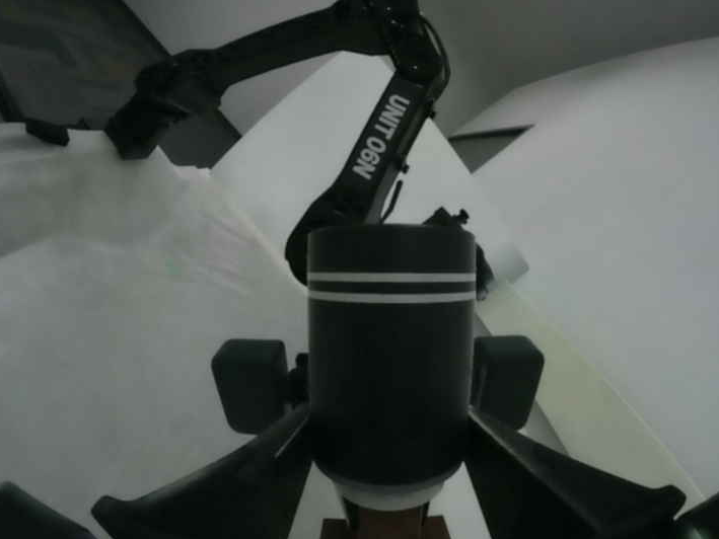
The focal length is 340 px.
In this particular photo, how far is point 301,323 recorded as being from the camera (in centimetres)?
69.5

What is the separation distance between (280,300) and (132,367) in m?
0.404

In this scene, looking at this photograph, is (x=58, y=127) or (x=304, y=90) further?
(x=304, y=90)

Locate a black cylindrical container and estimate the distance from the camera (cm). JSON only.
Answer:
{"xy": [404, 416], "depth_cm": 7.9}

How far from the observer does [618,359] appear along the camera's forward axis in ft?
1.581

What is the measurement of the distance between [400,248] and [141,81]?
0.437 metres

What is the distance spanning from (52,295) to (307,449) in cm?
33.3

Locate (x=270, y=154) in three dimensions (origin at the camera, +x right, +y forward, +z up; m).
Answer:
(-0.219, 0.775, 0.282)

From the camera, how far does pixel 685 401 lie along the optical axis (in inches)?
12.51

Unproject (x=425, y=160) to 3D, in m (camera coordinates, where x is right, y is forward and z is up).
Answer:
(0.161, 0.791, 0.269)

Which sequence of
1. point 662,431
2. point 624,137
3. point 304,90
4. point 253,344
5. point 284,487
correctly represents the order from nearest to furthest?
point 284,487 → point 253,344 → point 662,431 → point 304,90 → point 624,137

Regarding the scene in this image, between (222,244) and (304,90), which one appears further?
(304,90)

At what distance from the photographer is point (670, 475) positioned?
240 millimetres

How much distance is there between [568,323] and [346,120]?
69.7 centimetres

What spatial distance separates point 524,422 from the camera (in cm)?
17.6

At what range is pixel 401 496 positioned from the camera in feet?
0.280

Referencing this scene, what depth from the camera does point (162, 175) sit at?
18.89 inches

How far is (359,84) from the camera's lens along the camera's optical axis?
28.40 inches
